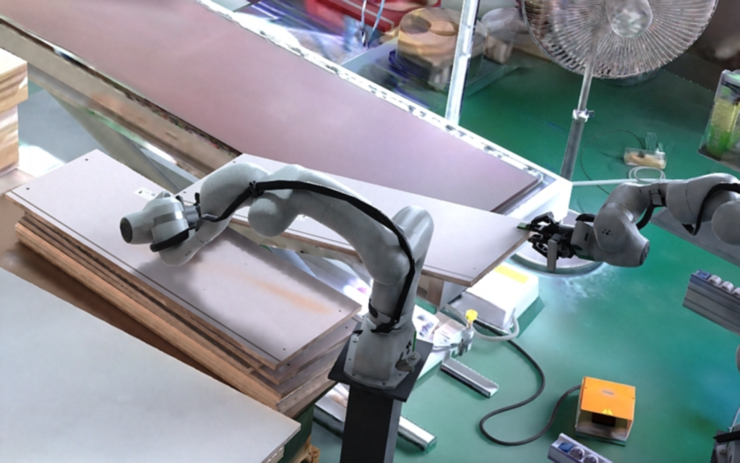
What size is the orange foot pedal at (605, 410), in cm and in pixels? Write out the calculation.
True span ≈ 21.5 cm
Edges: (599, 441), (611, 382)
Span in pixels = √((611 − 599)² + (441 − 382)²) = 60 px
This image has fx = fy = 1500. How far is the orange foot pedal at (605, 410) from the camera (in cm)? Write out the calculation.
Distance from the camera = focal length × true span ÷ span in pixels = 1500 × 21.5 ÷ 60 = 537.5 cm
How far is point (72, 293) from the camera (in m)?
4.21
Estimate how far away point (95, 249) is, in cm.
411.4
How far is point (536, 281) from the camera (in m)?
5.57
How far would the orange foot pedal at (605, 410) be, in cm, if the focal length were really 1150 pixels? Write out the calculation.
Distance from the camera = focal length × true span ÷ span in pixels = 1150 × 21.5 ÷ 60 = 412.1 cm
